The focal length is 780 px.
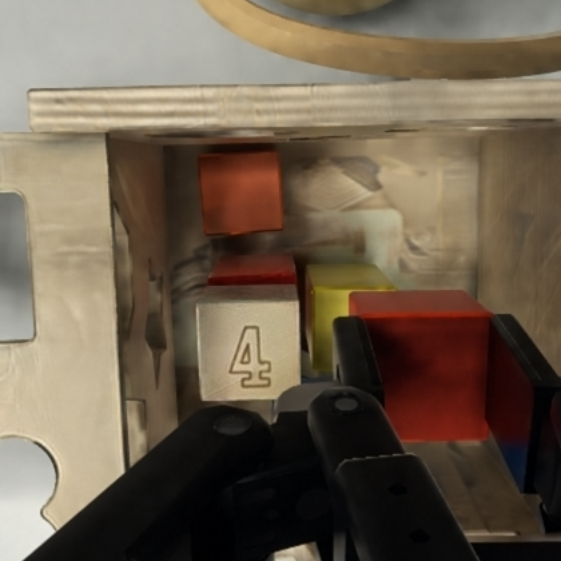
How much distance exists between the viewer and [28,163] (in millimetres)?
178

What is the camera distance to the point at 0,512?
327 millimetres

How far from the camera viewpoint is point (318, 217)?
0.304 metres

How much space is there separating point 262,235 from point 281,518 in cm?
19.2

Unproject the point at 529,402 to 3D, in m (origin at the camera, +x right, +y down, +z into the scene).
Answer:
(0.044, 0.021, 0.136)

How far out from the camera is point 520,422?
0.141 meters

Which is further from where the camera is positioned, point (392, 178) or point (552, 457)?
point (392, 178)

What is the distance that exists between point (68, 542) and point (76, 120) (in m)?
0.097

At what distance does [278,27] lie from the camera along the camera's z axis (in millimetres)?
92

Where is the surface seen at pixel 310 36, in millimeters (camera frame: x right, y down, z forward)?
(4, -28, 91)

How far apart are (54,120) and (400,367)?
0.292 feet

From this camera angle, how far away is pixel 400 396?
166 mm

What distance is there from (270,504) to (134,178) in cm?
14.2

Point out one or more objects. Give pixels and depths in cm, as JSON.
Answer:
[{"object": "orange-red cube", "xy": [227, 184], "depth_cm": 27.5}, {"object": "natural wood block", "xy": [263, 326], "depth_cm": 22.4}, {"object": "red block", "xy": [267, 273], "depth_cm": 25.3}]

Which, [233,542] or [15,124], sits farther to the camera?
[15,124]

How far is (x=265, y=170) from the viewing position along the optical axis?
0.274 m

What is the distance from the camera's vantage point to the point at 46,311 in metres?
0.183

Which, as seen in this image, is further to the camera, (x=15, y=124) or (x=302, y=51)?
(x=15, y=124)
